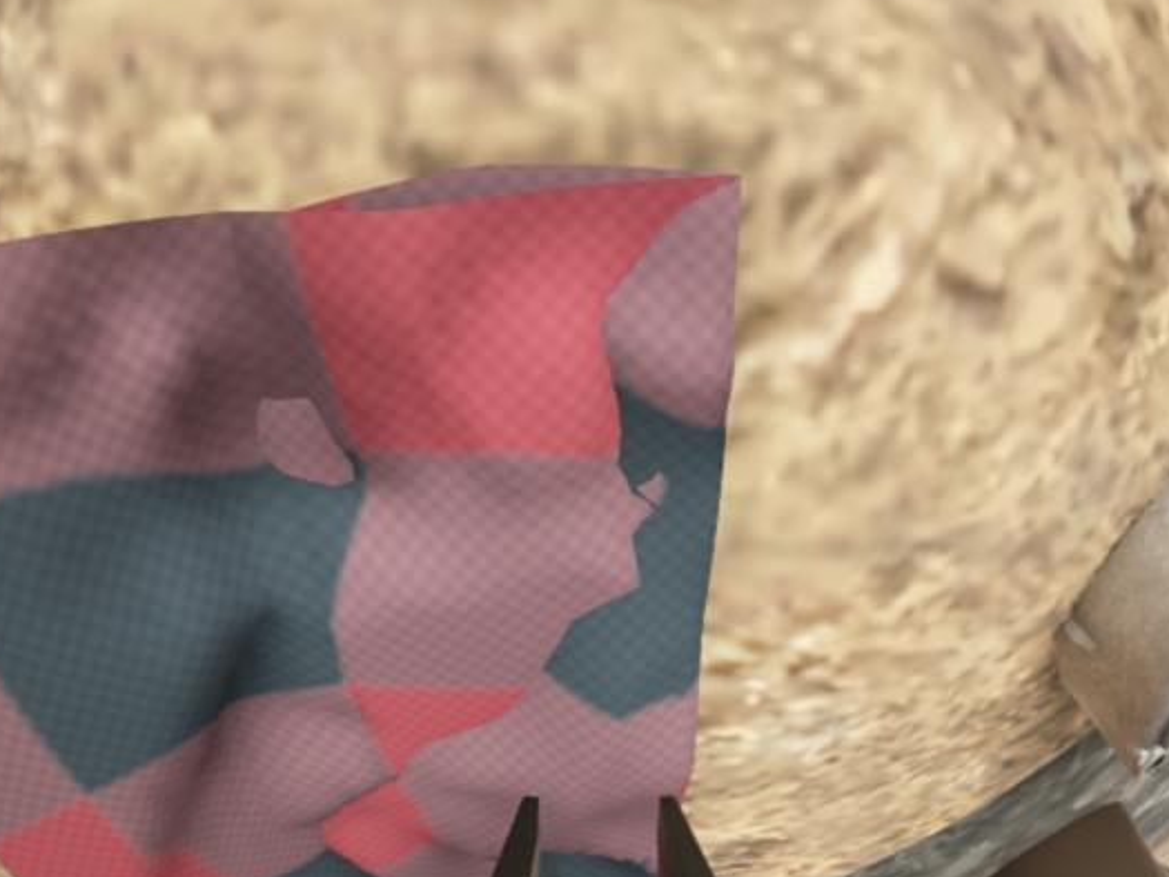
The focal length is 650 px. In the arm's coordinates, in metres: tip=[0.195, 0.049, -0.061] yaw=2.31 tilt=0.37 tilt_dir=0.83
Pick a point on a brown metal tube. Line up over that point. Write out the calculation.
Brown metal tube: pixel (1098, 871)
Where the gripper would land: (596, 792)
Offset right in the picture: about 0.274 m
Offset up in the picture: about -0.182 m
Picture right, in the arm's axes = (cos(yaw), sin(yaw)) = (cos(2.31), sin(2.31)) = (-0.674, 0.739)
Picture up, in the arm's axes = (-sin(yaw), cos(yaw)) = (-0.739, -0.674)
Move = offset right * picture right + offset up * picture up = 0.274 * (-0.674, 0.739) + (-0.182) * (-0.739, -0.674) = (-0.050, 0.325) m
New position = tip + move = (0.195, 0.049) + (-0.050, 0.325) = (0.145, 0.374) m
Length of the move = sqrt((-0.050)^2 + 0.325^2) = 0.329 m
Lined up already (within 0.02 m)? 0.329 >= 0.02, so no
